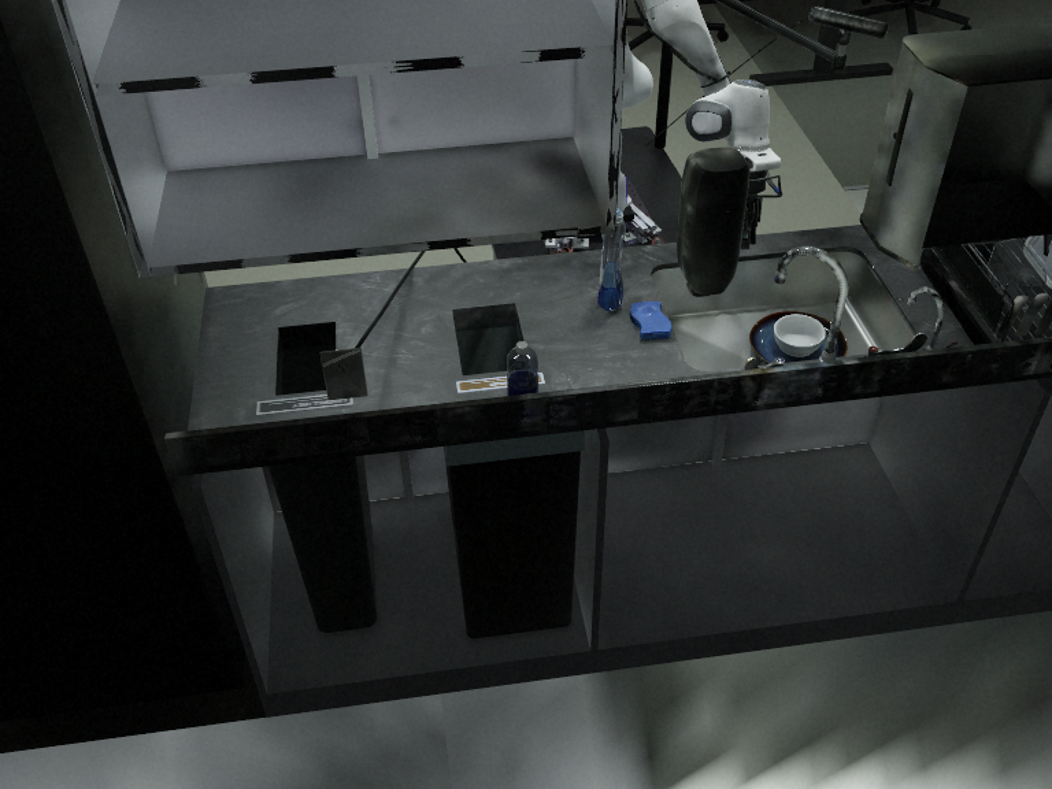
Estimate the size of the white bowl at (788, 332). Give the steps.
Actual size ≈ 12.2 cm
Edge pixels: (774, 335), (825, 335)
Apparent size = 825 − 774 = 51 px
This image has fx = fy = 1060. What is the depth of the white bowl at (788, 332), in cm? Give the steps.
Depth = focal length × actual size / apparent size = 1060 × 12.2 / 51 = 253.6 cm
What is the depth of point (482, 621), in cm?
262.3
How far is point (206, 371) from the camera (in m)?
2.269
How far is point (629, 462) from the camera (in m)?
3.069
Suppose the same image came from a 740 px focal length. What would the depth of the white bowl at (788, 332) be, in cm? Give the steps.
Depth = focal length × actual size / apparent size = 740 × 12.2 / 51 = 177.0 cm
